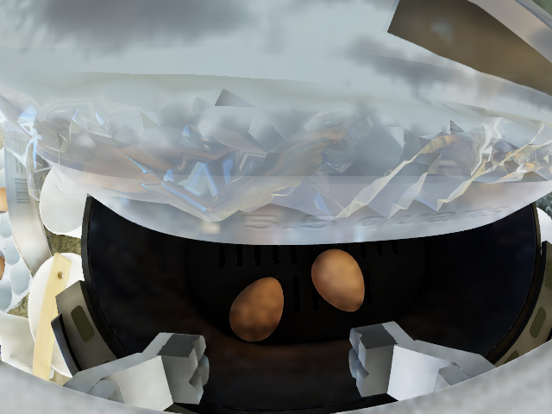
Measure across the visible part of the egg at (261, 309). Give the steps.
Physical size ≈ 3.5 cm
Edges: (236, 297), (280, 319)
Size in the image = √((280 − 236)² + (319 − 297)²) = 49 px
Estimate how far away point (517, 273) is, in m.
0.108
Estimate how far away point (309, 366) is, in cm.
13.5
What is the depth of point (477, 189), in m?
0.047
